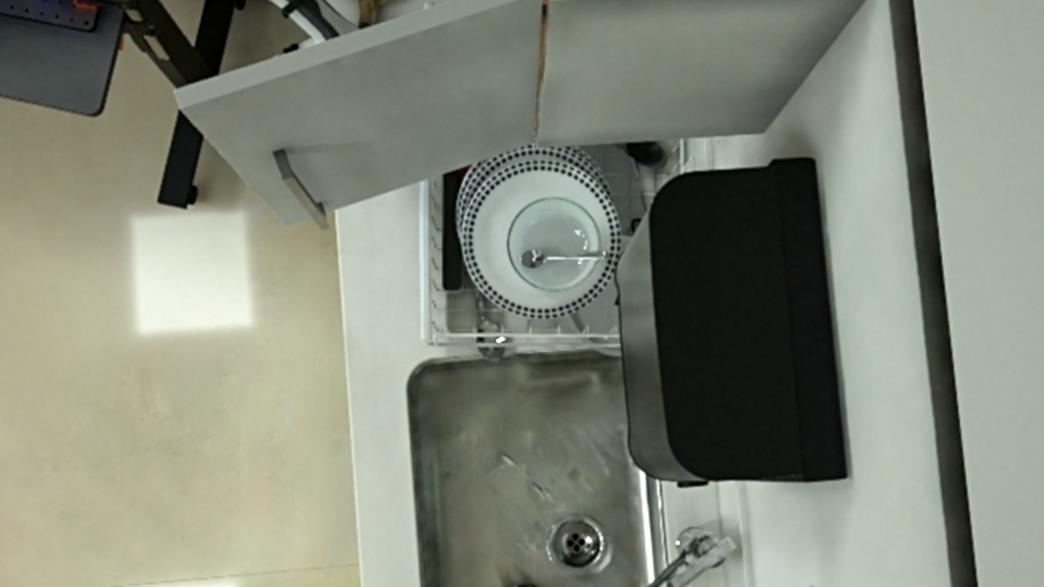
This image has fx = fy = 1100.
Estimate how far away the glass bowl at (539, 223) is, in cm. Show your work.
Physical size ≈ 15.2 cm
Opposite edges: (553, 196), (553, 291)
Apparent size = 291 - 196 = 95 px
Depth = focal length · physical size / apparent size = 1100 · 15.2 / 95 = 176.0 cm
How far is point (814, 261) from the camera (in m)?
1.219
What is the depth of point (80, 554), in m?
2.659
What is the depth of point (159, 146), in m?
2.748
